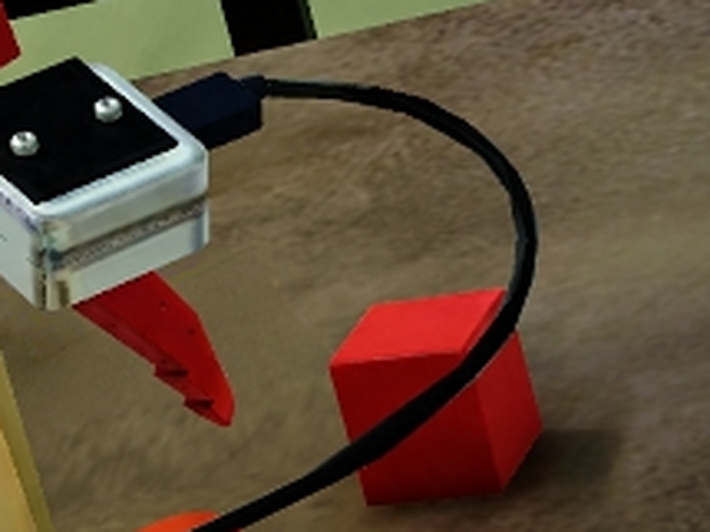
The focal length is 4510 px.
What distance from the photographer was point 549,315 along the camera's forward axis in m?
1.190

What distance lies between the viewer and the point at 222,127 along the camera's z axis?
916mm

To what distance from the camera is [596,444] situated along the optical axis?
1.097m

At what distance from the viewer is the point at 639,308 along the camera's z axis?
3.864 feet

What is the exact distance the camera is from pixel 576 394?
3.711ft

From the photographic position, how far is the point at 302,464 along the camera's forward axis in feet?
3.717

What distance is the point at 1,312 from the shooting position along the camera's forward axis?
1.307 m

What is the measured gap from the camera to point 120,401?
121.0 centimetres

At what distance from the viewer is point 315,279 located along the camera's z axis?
126.5 cm

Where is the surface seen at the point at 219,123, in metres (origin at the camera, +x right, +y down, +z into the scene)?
(-0.027, -0.029, 0.915)

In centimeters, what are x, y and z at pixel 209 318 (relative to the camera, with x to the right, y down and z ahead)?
(-4.0, 1.5, 125.5)
